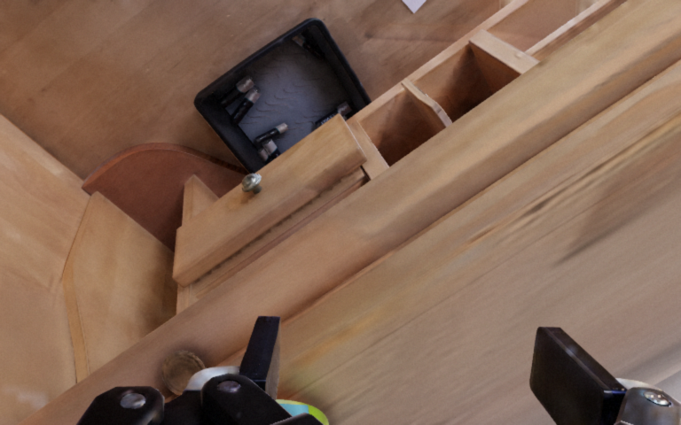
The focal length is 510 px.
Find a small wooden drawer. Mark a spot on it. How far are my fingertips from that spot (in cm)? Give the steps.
Where the fingertips would meet: pixel (403, 335), depth: about 16.7 cm
Small wooden drawer: pixel (237, 208), depth: about 48.4 cm
Forward = object depth - fingertip depth = 48.4 - 16.7 = 31.7 cm
Right of the fingertips: about -11.9 cm
Down from the fingertips: about -4.4 cm
Total distance = sqrt(forward^2 + right^2 + down^2) = sqrt(31.7^2 + (-11.9)^2 + (-4.4)^2) = 34.1 cm
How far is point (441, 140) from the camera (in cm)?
30.5
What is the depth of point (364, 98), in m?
0.61
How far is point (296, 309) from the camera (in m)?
0.32
